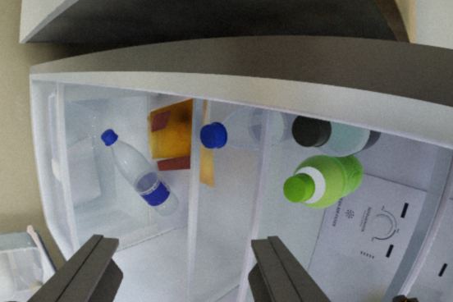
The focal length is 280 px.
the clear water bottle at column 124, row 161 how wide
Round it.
About 7cm
